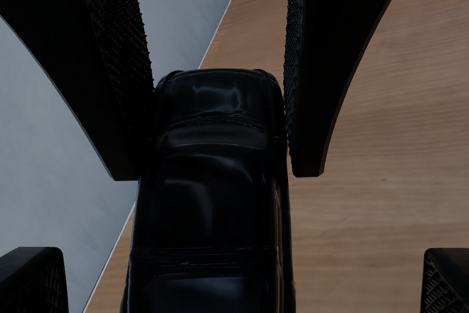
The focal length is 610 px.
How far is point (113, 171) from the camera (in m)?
0.111
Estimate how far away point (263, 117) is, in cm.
11.9
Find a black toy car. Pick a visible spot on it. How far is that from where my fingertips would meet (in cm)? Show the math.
Where the fingertips would meet: at (250, 300), depth ≈ 8.9 cm
Black toy car: at (229, 213), depth ≈ 9.5 cm
Ahead = object depth - fingertip depth = 9.5 - 8.9 = 0.6 cm
Right of the fingertips ≈ -0.4 cm
Down from the fingertips ≈ -1.2 cm
Straight-line distance = √(ahead² + right² + down²) = √(0.6² + (-0.4)² + (-1.2)²) = 1.4 cm
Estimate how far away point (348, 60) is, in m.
0.094
